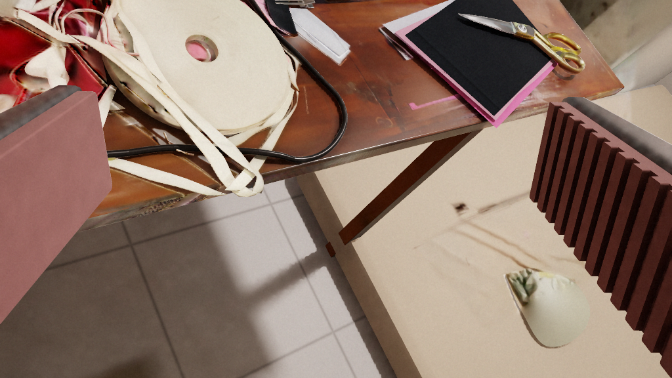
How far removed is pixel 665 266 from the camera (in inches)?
2.53

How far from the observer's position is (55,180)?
0.08 meters

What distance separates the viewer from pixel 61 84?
0.39m

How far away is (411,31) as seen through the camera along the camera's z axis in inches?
25.71

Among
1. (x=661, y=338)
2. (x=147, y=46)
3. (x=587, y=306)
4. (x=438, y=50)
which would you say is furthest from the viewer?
(x=587, y=306)

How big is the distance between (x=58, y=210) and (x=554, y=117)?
84 millimetres

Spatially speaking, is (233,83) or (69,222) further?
(233,83)

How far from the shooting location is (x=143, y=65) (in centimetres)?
43.5

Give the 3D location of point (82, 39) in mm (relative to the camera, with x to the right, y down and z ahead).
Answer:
(-203, -119, 421)

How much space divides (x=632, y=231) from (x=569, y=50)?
32.02 inches

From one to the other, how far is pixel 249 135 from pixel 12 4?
0.20 meters

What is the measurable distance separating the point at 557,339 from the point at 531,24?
108.8 cm

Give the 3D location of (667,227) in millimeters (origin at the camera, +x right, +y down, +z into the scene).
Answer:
(39, 5, 62)

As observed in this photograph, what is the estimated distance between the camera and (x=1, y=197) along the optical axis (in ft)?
0.21

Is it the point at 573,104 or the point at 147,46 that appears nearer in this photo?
the point at 573,104

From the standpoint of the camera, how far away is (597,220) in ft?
0.26

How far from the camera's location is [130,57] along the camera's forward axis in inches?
17.01
